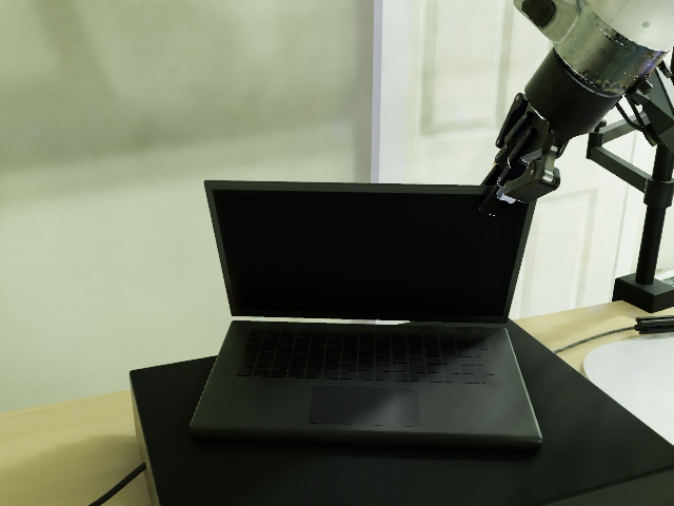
Where along the depth axis is the laptop at 391,226, counting from the camera? Report lengths in m. Use a full sentence.
Answer: In this image, the depth of the laptop at 391,226 is roughly 0.81 m.
Where along the depth axis is the spot at 605,475, counting from the camera? Report lengths in m. Use a full sentence.
Answer: In this image, the depth of the spot at 605,475 is roughly 0.69 m.
Where along the depth axis is the spot at 588,403, counting from the camera? Report lengths in m. Use a full sentence.
Answer: In this image, the depth of the spot at 588,403 is roughly 0.80 m.
Where along the depth axis is the spot at 460,17, counting from the camera? Report lengths in m. Use a full sentence.
Answer: In this image, the depth of the spot at 460,17 is roughly 1.67 m.
